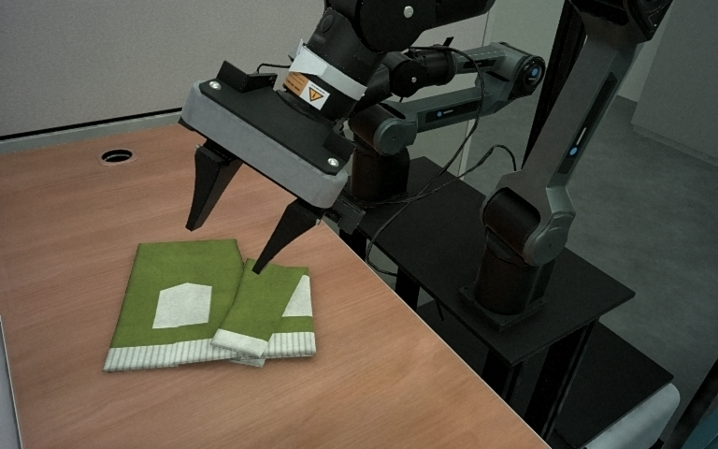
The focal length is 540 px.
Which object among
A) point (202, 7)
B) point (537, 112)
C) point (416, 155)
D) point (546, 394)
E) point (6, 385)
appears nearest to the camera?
point (6, 385)

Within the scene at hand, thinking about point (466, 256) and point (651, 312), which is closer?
point (466, 256)

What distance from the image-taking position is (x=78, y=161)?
990mm

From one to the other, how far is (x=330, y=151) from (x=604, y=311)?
21.32 inches

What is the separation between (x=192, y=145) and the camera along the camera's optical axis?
1072mm

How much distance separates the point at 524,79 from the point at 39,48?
0.844 metres

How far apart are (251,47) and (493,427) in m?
0.918

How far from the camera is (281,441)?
54.4cm

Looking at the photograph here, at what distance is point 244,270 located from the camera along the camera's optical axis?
73.1 centimetres

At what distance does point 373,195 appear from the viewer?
899mm

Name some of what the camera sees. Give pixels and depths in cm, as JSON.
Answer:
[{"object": "green garment", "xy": [177, 324], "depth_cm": 66.1}]

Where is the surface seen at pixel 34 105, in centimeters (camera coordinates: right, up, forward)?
(-59.4, 21.8, 99.0)

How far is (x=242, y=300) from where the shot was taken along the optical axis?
684 millimetres

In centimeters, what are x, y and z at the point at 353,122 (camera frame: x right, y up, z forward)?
(-0.8, 16.4, 87.0)

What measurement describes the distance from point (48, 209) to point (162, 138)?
290 millimetres

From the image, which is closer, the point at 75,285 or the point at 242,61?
the point at 75,285

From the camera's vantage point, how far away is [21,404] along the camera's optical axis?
1.838 ft

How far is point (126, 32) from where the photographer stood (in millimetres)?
1015
